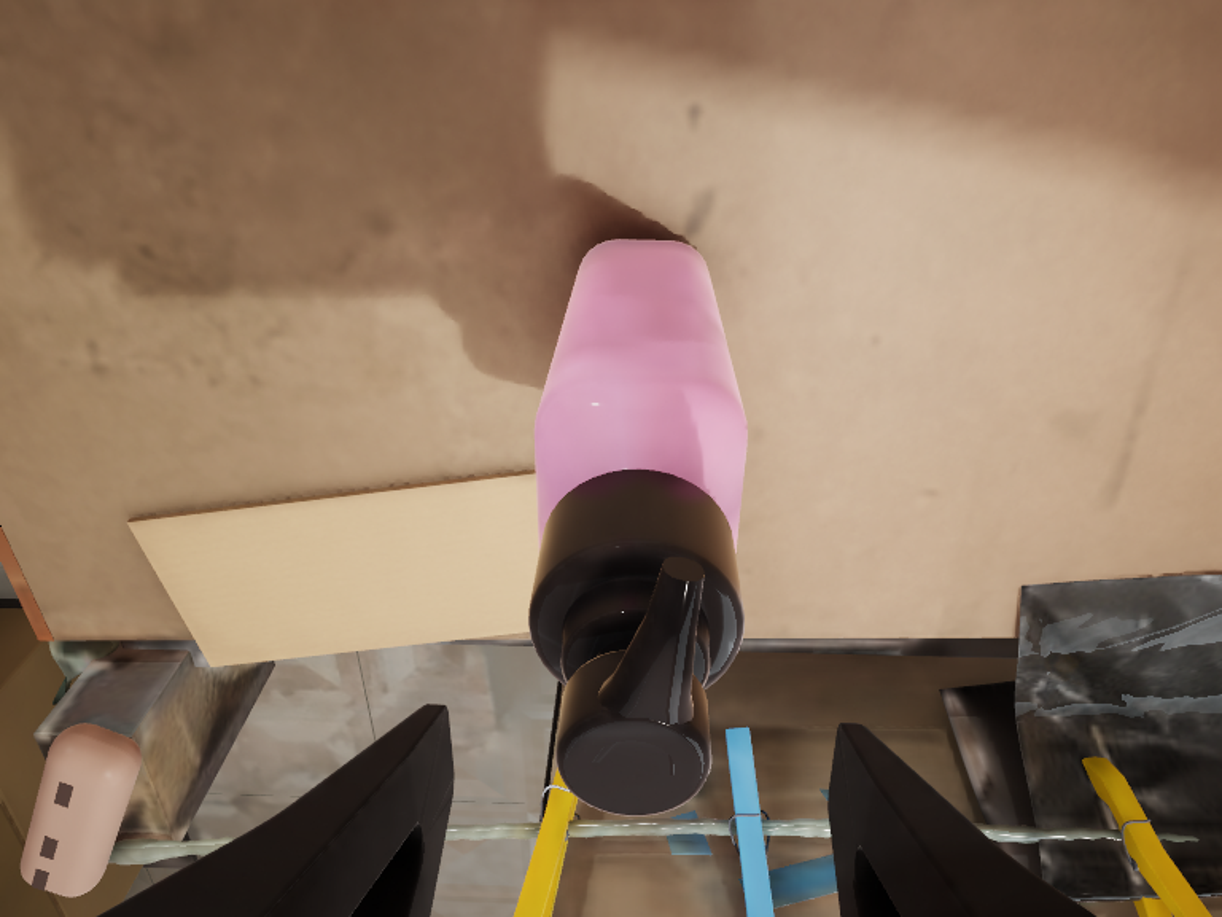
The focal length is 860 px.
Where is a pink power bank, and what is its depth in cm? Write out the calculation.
Position in the image: (105, 774)
Edge pixels: (36, 796), (120, 824)
Size in pixels = sqrt((120 - 36)^2 + (824 - 796)^2) = 89 px
Actual size ≈ 3.1 cm
Depth = focal length * actual size / size in pixels = 860 * 3.1 / 89 = 30.0 cm
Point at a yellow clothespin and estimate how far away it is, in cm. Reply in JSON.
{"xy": [533, 901], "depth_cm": 29.5}
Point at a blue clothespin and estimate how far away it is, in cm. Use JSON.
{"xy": [751, 850], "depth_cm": 31.5}
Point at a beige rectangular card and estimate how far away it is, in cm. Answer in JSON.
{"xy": [478, 545], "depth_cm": 29.3}
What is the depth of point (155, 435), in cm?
28.1
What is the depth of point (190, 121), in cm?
23.1
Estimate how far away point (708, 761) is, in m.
0.12
